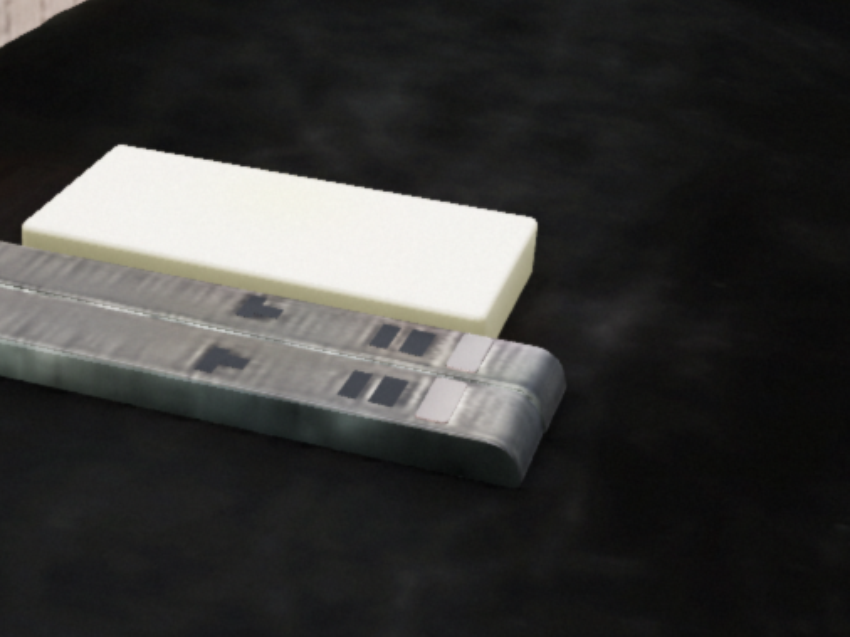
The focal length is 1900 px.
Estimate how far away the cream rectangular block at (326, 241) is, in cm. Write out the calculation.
Actual span ~ 15.5 cm
Edge pixels: (62, 190), (527, 280)
Span in the image = sqrt((527 - 62)**2 + (280 - 190)**2) = 474 px
Distance from the camera = focal length * actual span / span in the image = 1900 * 15.5 / 474 = 62.1 cm
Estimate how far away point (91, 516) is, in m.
0.489
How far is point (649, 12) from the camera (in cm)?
90.0
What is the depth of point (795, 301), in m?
0.625
